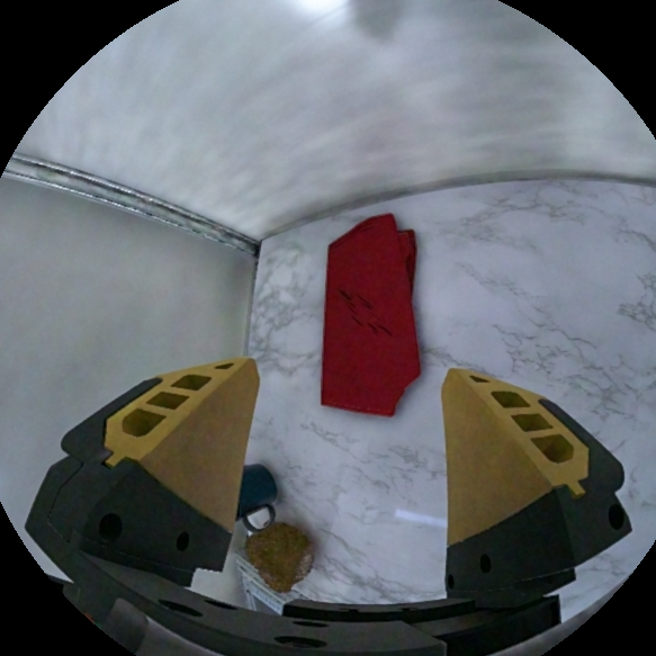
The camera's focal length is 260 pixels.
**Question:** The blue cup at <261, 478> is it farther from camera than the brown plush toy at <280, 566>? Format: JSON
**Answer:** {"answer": true}

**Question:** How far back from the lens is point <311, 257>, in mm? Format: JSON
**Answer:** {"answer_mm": 399}

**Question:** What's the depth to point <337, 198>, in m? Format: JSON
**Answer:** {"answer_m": 0.365}

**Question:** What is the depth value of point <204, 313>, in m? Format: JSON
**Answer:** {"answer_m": 0.459}

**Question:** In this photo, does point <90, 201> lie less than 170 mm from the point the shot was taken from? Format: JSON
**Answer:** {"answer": false}

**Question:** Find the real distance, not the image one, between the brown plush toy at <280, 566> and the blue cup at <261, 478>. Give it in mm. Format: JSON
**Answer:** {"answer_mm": 147}

